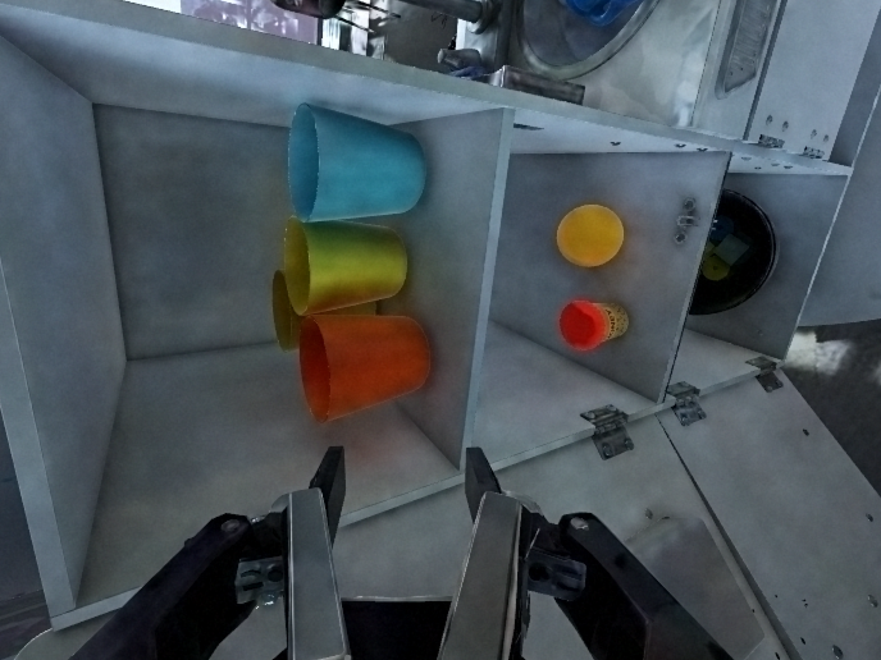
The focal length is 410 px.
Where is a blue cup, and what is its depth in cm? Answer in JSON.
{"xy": [355, 155], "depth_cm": 25.7}
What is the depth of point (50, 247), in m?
0.20
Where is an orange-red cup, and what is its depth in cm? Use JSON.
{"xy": [339, 348], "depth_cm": 26.7}
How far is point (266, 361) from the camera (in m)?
0.44
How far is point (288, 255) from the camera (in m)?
0.34
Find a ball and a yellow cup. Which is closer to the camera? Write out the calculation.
Ball: pixel (605, 237), depth ~ 39.6 cm
Yellow cup: pixel (341, 269), depth ~ 29.3 cm
Comparison: 29.3 < 39.6
Closer: yellow cup
